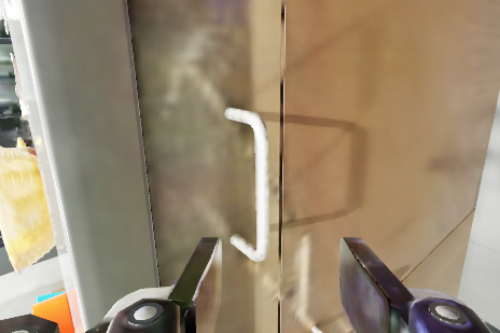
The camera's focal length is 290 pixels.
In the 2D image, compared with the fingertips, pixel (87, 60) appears higher.
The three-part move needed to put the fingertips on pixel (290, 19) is 0.02 meters to the right, 0.13 meters up and 0.13 meters forward.
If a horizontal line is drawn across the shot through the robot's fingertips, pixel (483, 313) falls below it.
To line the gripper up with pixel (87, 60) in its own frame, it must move 0.07 meters up.
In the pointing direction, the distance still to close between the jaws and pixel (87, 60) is 0.03 meters.
